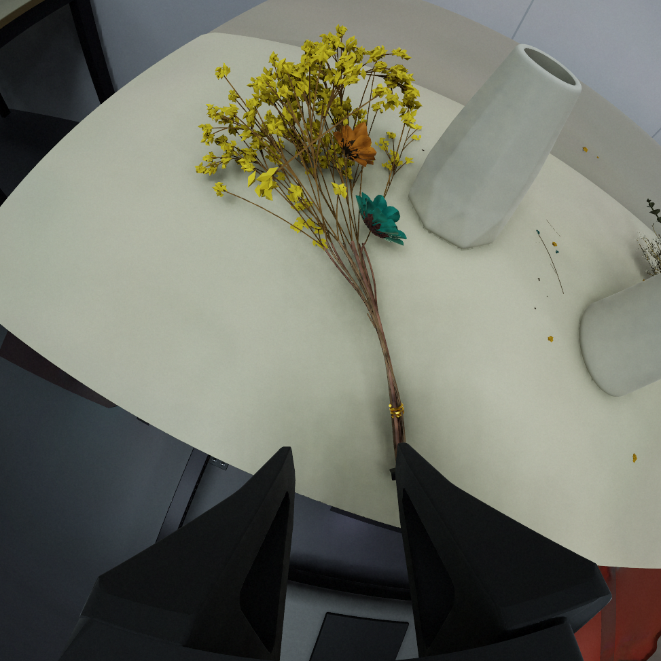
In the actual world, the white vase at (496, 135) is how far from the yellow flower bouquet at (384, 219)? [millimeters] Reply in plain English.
As the crow flies, the white vase at (496, 135) to the yellow flower bouquet at (384, 219) is 80 millimeters.
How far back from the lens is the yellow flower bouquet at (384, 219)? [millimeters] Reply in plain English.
The yellow flower bouquet at (384, 219) appears at a camera distance of 181 millimeters.
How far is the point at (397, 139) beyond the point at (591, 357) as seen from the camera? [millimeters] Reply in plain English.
The front-to-back separation from the point at (591, 357) back to the point at (397, 139) is 53 millimeters.
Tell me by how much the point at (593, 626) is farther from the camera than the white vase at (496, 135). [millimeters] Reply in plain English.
The depth of the point at (593, 626) minus the depth of the white vase at (496, 135) comes out to 632 millimeters.
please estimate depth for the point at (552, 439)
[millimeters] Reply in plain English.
The depth of the point at (552, 439) is 200 millimeters.
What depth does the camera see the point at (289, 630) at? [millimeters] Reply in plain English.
The distance between the lens and the point at (289, 630) is 581 millimeters.
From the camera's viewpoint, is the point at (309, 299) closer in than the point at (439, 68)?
Yes
